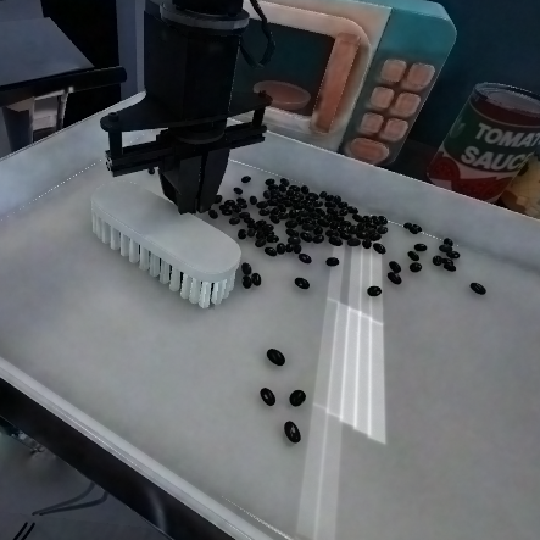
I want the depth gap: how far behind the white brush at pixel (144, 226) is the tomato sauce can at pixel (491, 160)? 123 mm
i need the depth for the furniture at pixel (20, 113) 592 mm
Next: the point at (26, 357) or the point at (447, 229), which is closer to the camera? the point at (26, 357)
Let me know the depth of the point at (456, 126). 328 mm
